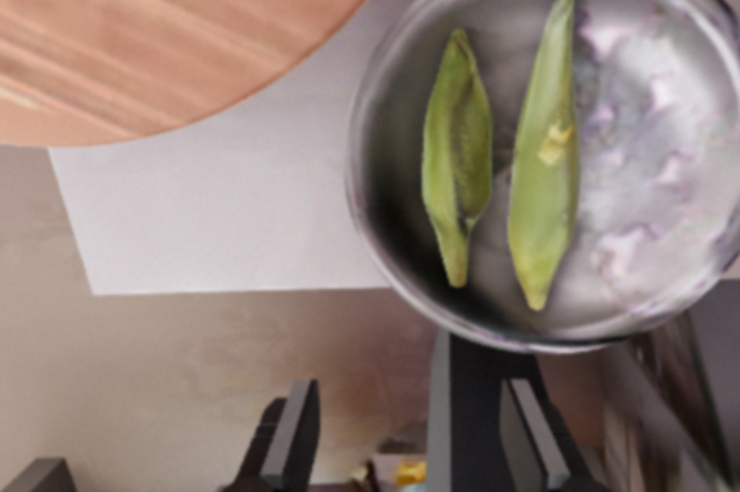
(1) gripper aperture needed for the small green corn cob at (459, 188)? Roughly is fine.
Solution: Approximately 2 in.
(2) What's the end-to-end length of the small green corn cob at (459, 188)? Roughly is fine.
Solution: close to 7 in
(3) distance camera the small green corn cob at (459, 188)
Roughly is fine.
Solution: It's roughly 12 in from the lens.
